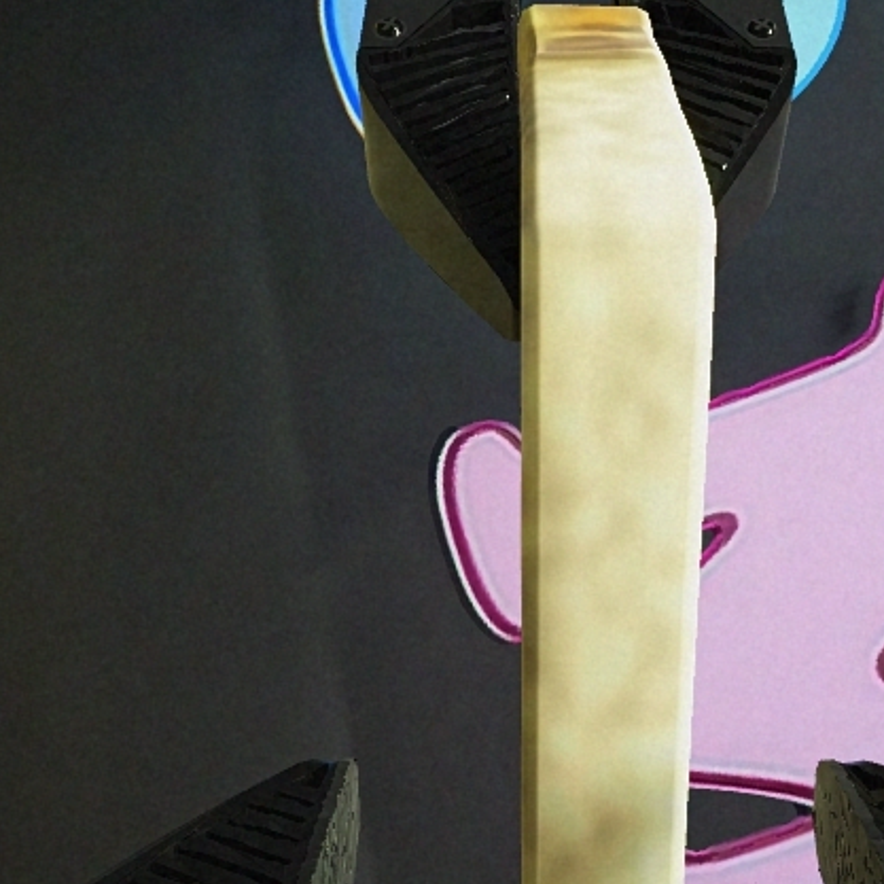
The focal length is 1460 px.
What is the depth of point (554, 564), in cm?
14.7
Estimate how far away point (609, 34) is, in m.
0.19
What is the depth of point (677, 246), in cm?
13.5
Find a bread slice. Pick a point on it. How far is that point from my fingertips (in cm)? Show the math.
Where the fingertips would meet: at (585, 773), depth ≈ 15.2 cm
Bread slice: at (622, 444), depth ≈ 14.2 cm
Forward = object depth - fingertip depth = 14.2 - 15.2 = -1.0 cm
Right of the fingertips ≈ 0.3 cm
Down from the fingertips ≈ -3.5 cm
Total distance = √(forward² + right² + down²) = √((-1.0)² + 0.3² + (-3.5)²) = 3.7 cm
